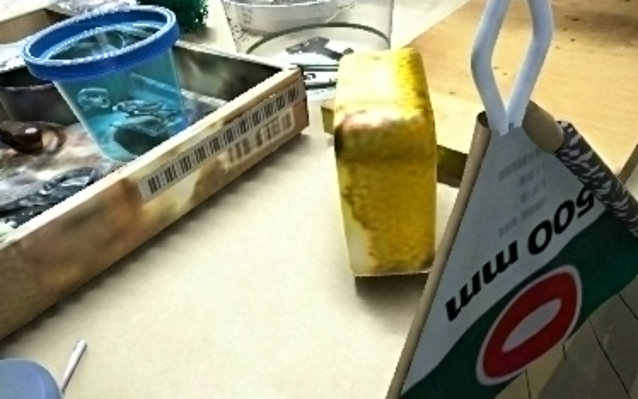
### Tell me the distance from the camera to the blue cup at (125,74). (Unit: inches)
10 in

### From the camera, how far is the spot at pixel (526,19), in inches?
14 in

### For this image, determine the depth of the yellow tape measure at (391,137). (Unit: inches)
7 in

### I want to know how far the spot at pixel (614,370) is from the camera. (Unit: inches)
5 in

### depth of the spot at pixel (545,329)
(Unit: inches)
4 in

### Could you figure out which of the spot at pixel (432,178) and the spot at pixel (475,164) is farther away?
the spot at pixel (432,178)

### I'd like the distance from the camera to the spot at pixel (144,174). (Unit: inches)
9 in

